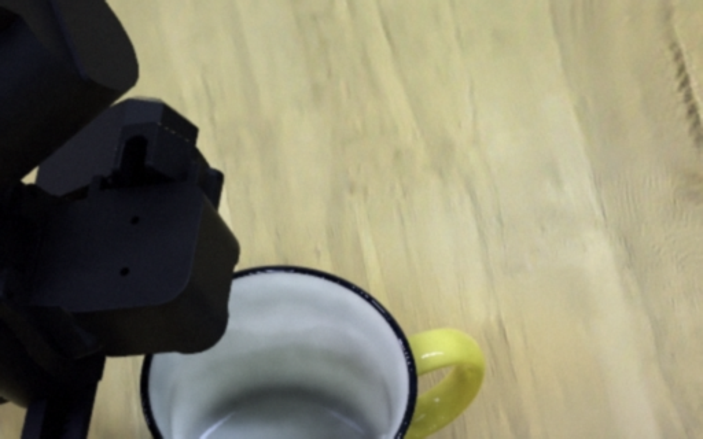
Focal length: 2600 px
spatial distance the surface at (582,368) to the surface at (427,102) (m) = 0.142
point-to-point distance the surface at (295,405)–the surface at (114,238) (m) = 0.160
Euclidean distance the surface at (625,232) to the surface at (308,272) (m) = 0.188
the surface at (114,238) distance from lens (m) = 0.848
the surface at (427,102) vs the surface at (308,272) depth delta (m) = 0.173
